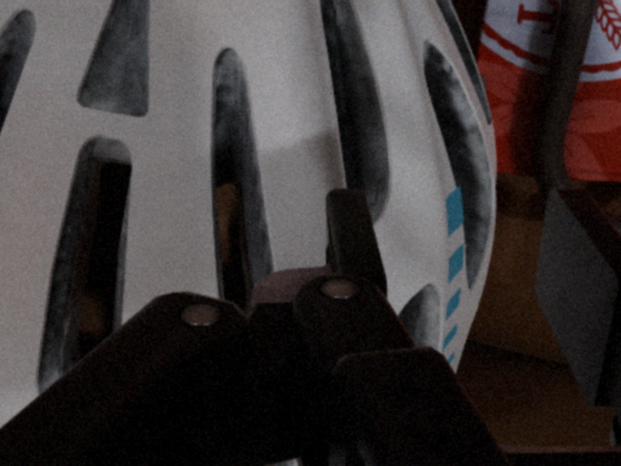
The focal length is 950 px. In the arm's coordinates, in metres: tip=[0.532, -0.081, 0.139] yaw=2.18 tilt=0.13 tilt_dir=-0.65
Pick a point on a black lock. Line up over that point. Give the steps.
Black lock: pixel (553, 167)
Going straight down, the gripper lands at: (437, 75)
Offset right in the picture ≈ 0.075 m
Offset up in the picture ≈ -0.117 m
Picture right, in the arm's axes = (cos(yaw), sin(yaw)) = (cos(2.18), sin(2.18)) = (-0.572, 0.820)
Picture up, in the arm's axes = (-sin(yaw), cos(yaw)) = (-0.820, -0.572)
Move = offset right · picture right + offset up · picture up = 0.075 · (-0.572, 0.820) + (-0.117) · (-0.820, -0.572) = (0.053, 0.128) m
Target = tip + move = (0.532, -0.081) + (0.053, 0.128) = (0.585, 0.047) m
Length of the move = √(0.053² + 0.128²) = 0.139 m
Already lined up (within 0.02 m)? 0.139 ≥ 0.02, so no
